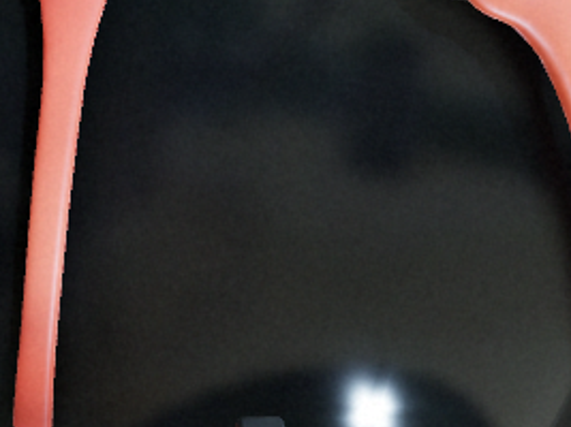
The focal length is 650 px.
How much farther from the camera is the spot at pixel (146, 415) than the spot at pixel (232, 152)?
A. 0.03 metres B. 0.05 metres

B. 0.05 metres

how far between the spot at pixel (152, 220) and the spot at pixel (482, 400)
A. 0.19 metres B. 0.04 metres C. 0.09 metres

A. 0.19 metres

i need the depth for the spot at pixel (206, 257)
A. 0.15 metres B. 0.10 metres C. 0.24 metres

C. 0.24 metres

What's the as-the-crow-flies distance from the spot at pixel (236, 372) to the spot at pixel (206, 257)?
A. 0.03 metres B. 0.06 metres

B. 0.06 metres

